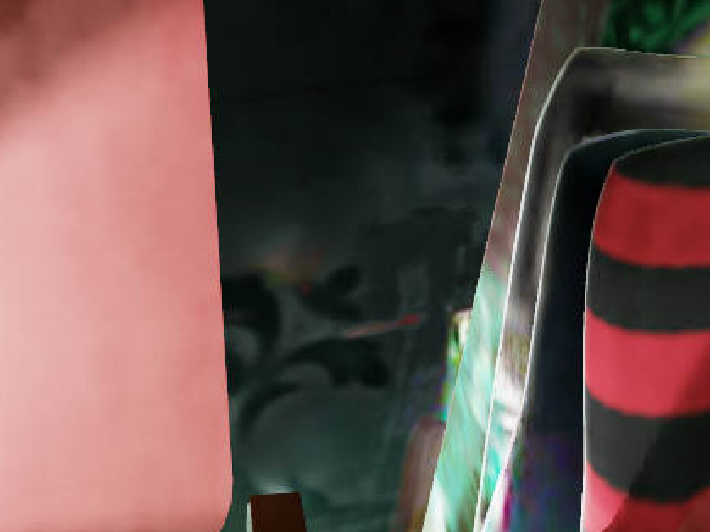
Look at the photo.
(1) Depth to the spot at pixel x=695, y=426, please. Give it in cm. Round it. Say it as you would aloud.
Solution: Nineteen centimetres.
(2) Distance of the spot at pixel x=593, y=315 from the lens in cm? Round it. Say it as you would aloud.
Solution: Nineteen centimetres.
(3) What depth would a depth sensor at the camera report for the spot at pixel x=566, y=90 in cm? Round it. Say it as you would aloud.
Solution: Twenty-one centimetres.
